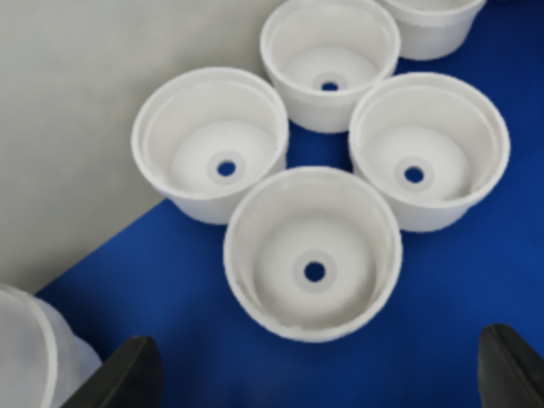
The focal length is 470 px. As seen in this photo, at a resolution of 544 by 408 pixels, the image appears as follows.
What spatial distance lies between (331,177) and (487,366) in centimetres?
7.0

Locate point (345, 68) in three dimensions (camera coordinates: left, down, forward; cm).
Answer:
(-3.1, -5.7, 19.1)

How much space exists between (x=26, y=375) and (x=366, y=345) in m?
0.092

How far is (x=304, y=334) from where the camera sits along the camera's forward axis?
125 millimetres

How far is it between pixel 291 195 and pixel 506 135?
0.232 feet

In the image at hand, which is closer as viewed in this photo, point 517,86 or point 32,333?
point 32,333

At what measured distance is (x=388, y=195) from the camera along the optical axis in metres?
0.138

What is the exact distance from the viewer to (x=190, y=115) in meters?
0.177

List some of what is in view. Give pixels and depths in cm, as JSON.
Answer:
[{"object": "white cup", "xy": [298, 209], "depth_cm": 16.2}]

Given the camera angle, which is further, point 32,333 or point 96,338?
point 96,338

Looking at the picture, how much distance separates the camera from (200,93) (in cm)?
16.9

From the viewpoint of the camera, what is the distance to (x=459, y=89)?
15.2 centimetres

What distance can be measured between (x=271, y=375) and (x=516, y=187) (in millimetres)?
108

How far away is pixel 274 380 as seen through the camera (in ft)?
0.493

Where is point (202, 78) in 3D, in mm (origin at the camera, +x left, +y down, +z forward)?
(24, -45, 165)

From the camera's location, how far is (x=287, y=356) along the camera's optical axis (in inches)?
6.00

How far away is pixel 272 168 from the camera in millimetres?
147
